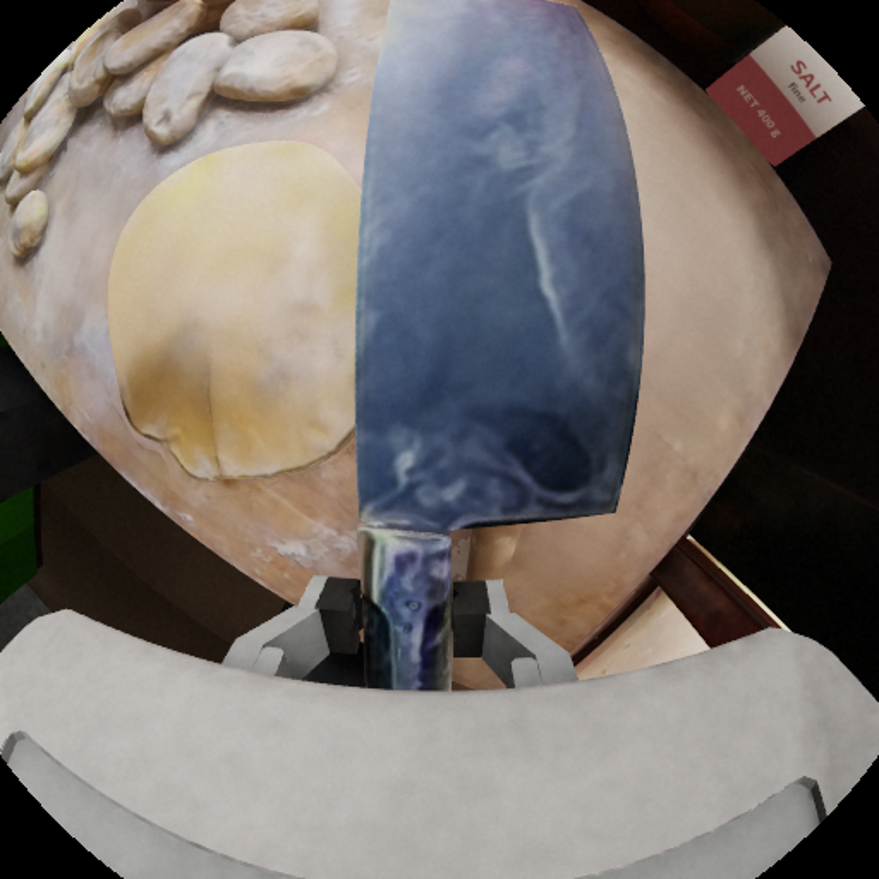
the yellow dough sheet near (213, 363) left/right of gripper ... Left
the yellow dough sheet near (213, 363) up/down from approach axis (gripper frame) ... 3 inches up
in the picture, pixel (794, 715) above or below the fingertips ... Below
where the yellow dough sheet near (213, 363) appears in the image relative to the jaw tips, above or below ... Above
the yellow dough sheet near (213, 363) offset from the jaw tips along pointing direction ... 3 inches
